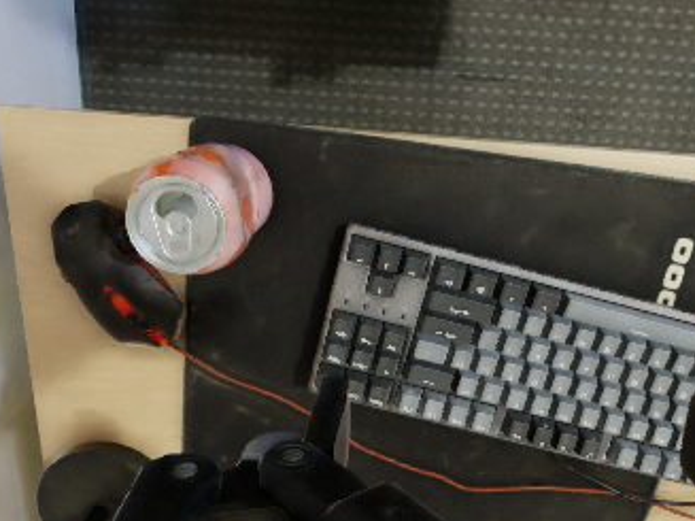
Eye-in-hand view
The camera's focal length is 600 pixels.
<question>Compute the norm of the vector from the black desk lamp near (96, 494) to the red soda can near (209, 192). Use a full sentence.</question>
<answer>The vector from the black desk lamp near (96, 494) to the red soda can near (209, 192) has a length of 330 mm.</answer>
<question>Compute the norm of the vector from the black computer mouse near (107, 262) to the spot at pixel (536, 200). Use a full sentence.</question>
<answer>The vector from the black computer mouse near (107, 262) to the spot at pixel (536, 200) has a length of 309 mm.</answer>
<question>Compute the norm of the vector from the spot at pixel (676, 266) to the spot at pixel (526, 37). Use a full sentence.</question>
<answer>The vector from the spot at pixel (676, 266) to the spot at pixel (526, 37) has a length of 808 mm.</answer>
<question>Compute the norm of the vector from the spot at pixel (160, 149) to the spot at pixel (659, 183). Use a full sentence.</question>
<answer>The vector from the spot at pixel (160, 149) to the spot at pixel (659, 183) has a length of 358 mm.</answer>
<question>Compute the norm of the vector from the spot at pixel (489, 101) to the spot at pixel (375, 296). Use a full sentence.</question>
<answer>The vector from the spot at pixel (489, 101) to the spot at pixel (375, 296) has a length of 829 mm.</answer>
